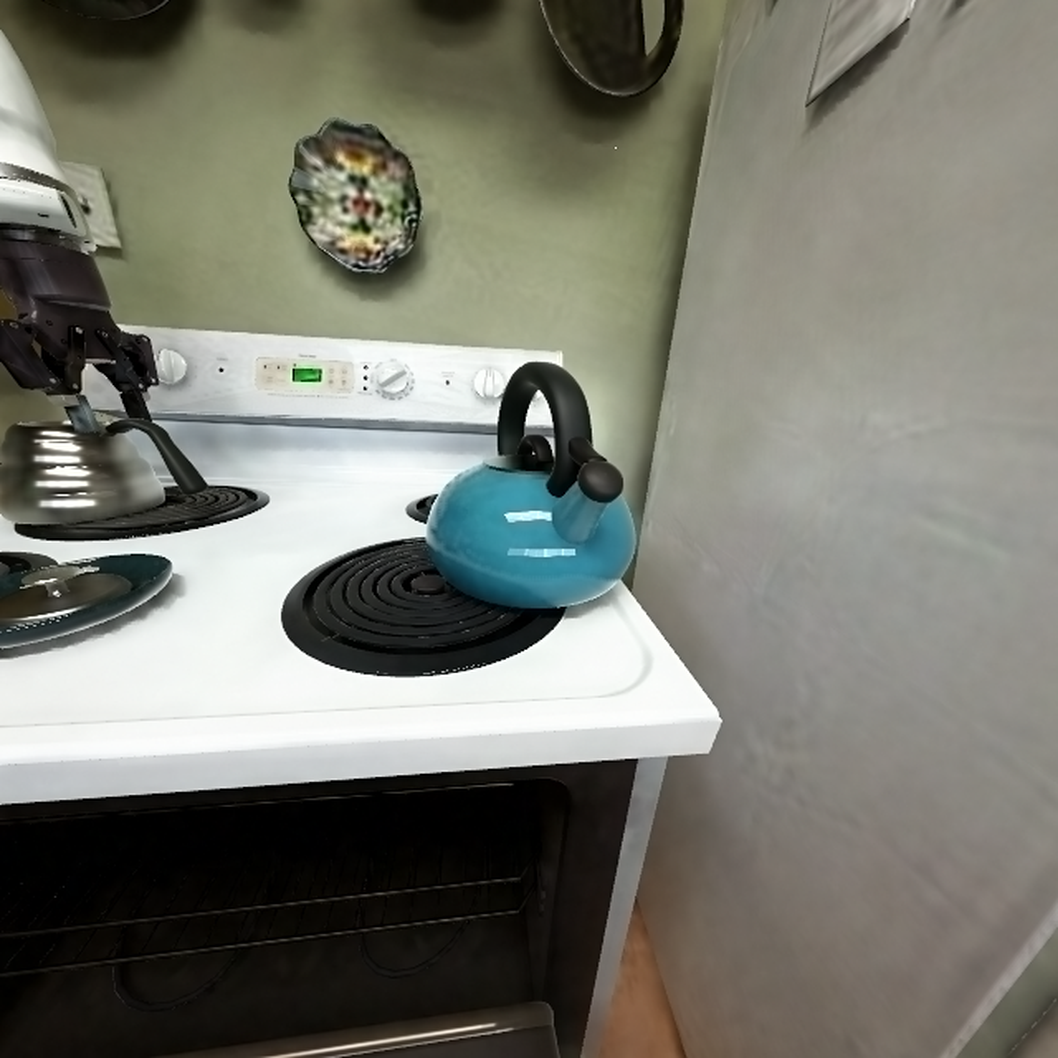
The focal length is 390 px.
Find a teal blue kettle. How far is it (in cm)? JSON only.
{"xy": [538, 544], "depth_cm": 28.1}
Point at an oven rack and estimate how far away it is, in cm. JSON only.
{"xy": [90, 962], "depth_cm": 36.2}
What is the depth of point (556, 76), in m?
0.674
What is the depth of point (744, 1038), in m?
0.520
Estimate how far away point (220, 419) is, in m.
0.658
